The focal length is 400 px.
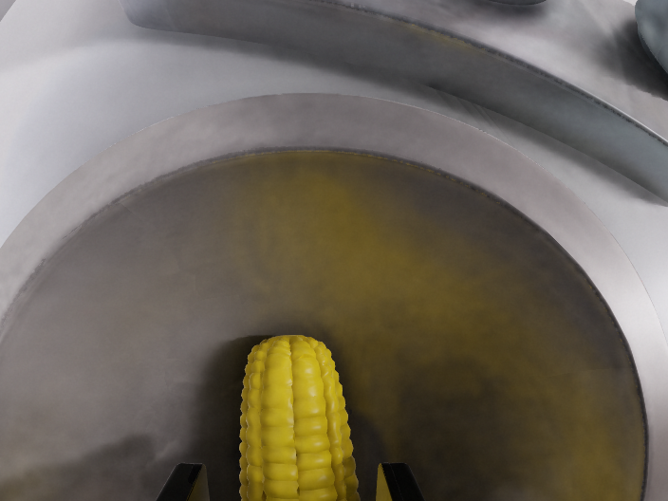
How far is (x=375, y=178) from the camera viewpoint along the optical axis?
0.073 m

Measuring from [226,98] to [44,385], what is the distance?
0.076 metres

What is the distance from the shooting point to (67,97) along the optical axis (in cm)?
6.9

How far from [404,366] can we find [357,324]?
0.018 metres

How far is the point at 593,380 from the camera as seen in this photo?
71 mm

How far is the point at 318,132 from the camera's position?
0.066 meters

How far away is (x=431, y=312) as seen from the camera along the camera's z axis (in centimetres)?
9.7

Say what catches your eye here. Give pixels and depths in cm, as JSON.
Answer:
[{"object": "yellow corn cob", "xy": [309, 425], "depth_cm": 8.1}]

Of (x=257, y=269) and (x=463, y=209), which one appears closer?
(x=463, y=209)

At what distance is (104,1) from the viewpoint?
0.247ft

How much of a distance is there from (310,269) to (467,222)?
4.0cm

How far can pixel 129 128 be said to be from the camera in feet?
0.221

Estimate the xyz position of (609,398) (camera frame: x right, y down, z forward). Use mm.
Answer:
(60, 30, 67)

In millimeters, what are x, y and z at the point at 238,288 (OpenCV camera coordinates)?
(-24, 9, 97)

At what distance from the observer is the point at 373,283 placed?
98 mm

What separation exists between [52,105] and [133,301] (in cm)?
5.0

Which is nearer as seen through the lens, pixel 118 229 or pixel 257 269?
pixel 118 229
